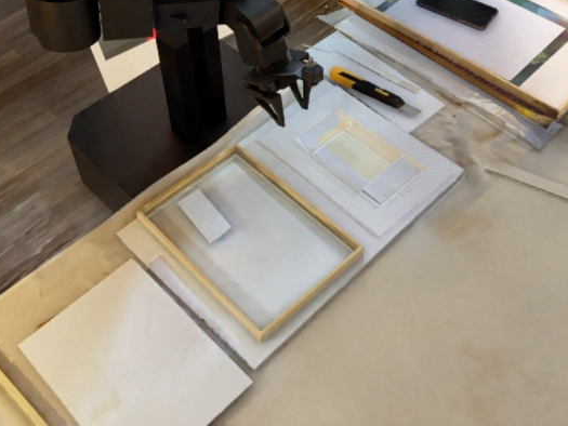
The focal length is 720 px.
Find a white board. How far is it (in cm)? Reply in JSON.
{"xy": [176, 368], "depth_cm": 95.4}
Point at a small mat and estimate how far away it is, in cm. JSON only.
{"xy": [387, 172], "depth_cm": 117.9}
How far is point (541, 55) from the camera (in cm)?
134.5
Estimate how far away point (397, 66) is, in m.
1.370
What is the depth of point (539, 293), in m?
1.026
